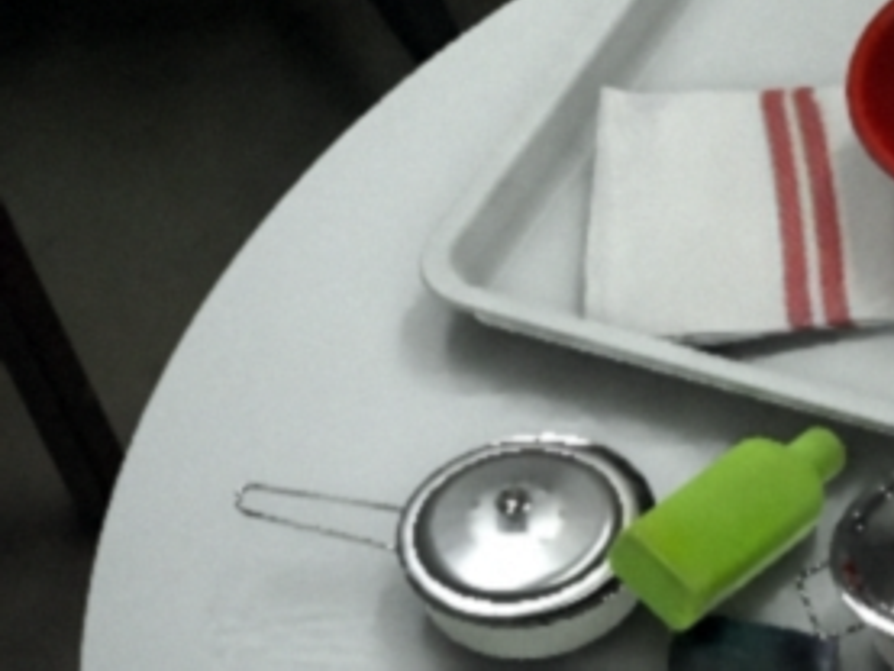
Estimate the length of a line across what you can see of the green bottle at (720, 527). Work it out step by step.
Actual size: about 4.3 cm
Opposite edges: (687, 484), (757, 574)
Size in the image = sqrt((757 - 687)^2 + (574 - 484)^2) = 114 px
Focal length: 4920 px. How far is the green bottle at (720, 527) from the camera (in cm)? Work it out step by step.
Depth = focal length * actual size / size in the image = 4920 * 4.3 / 114 = 185.6 cm
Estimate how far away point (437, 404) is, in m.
1.994
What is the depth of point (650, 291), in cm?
200.1
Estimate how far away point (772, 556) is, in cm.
188.8
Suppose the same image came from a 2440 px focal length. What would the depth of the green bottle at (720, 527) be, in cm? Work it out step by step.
Depth = focal length * actual size / size in the image = 2440 * 4.3 / 114 = 92.0 cm
